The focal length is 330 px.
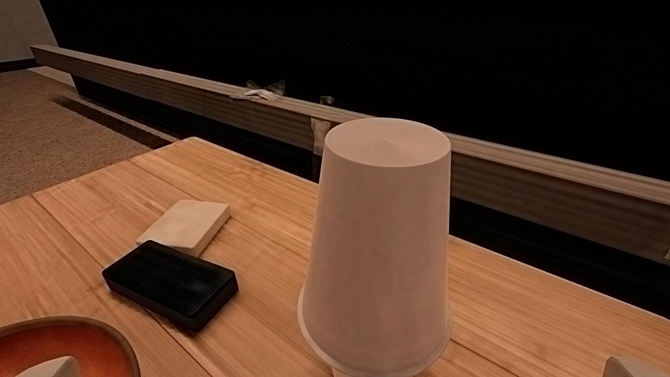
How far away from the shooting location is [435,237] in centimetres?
16.1

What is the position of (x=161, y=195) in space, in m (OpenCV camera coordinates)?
(-0.275, 0.010, 0.523)

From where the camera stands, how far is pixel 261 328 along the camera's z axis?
31.5 centimetres

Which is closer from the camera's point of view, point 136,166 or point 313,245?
point 313,245

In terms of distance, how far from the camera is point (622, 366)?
71 mm

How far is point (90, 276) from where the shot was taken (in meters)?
0.38

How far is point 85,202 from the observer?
50.8 cm

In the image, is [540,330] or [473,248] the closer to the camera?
[540,330]

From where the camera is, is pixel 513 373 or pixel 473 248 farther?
pixel 473 248

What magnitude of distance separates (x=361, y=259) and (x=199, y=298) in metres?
0.22

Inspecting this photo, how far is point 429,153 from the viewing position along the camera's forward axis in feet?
0.50

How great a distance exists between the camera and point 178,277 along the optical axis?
0.34m

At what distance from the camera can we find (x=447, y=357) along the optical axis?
0.942ft

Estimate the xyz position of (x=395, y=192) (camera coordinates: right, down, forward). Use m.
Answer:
(0.026, 0.002, 0.142)

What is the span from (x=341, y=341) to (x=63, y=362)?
0.448 ft

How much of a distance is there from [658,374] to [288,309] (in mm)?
300

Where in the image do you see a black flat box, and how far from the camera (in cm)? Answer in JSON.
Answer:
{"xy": [170, 286], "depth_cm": 32.7}

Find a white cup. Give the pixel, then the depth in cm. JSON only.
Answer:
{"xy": [386, 312], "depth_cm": 16.9}

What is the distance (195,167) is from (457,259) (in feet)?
1.54
